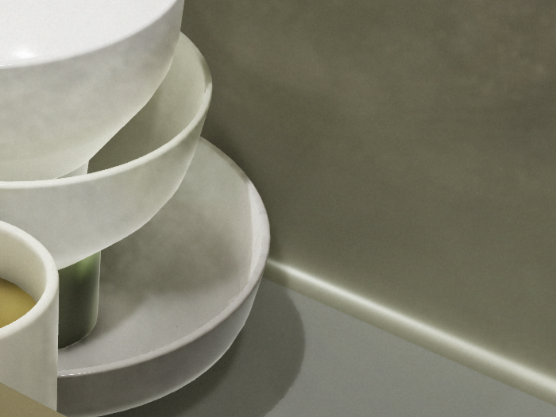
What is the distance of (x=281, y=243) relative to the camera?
955mm

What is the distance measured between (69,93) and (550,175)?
17.9 cm

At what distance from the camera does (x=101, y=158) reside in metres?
0.918

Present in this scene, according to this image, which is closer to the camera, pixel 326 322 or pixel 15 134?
pixel 15 134

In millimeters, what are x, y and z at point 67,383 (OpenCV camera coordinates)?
(-72, 60, 797)

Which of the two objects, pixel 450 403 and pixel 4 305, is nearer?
pixel 4 305

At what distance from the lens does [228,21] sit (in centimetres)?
93.6

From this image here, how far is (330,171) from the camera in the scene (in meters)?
0.924

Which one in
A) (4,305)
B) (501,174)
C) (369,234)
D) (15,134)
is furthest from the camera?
(369,234)

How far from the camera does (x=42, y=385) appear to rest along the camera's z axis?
72.8 cm

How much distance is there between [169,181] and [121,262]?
0.105 m

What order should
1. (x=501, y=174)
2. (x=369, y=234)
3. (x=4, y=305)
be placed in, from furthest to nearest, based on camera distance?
(x=369, y=234)
(x=501, y=174)
(x=4, y=305)

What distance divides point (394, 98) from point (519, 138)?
5.9cm

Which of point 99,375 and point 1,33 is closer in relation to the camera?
point 99,375

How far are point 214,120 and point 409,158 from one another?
10.3 cm

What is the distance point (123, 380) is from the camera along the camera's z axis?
0.806m

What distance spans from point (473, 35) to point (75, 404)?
7.84 inches

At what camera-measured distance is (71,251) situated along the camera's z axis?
0.826 metres

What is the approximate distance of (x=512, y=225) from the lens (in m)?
0.869

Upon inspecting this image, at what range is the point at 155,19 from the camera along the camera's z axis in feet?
2.721

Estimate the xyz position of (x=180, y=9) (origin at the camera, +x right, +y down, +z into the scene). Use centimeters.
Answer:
(-3.6, -7.3, 85.3)

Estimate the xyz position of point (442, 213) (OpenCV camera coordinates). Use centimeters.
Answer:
(6.3, 0.2, 89.1)

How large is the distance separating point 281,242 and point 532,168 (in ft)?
0.459
